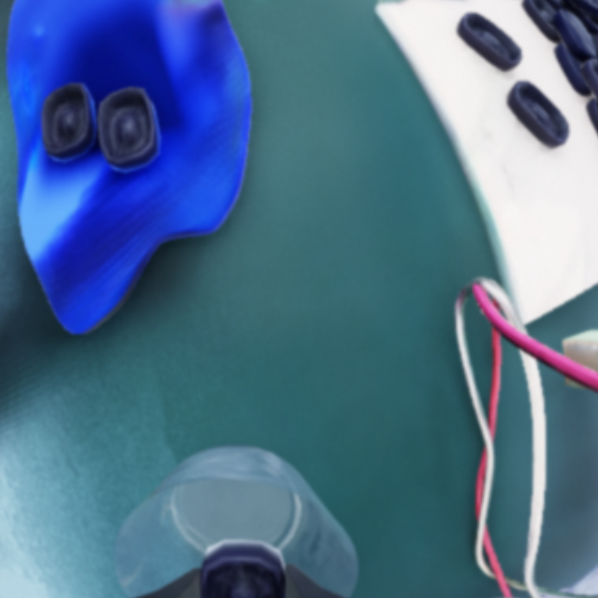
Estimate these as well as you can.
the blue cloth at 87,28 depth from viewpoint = 7.2 inches.
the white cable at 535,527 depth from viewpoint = 3.9 inches.
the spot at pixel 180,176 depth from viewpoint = 7.0 inches.
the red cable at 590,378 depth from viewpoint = 3.0 inches.
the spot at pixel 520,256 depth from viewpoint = 7.6 inches.
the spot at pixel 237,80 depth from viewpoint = 7.3 inches.
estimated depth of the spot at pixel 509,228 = 7.6 inches.
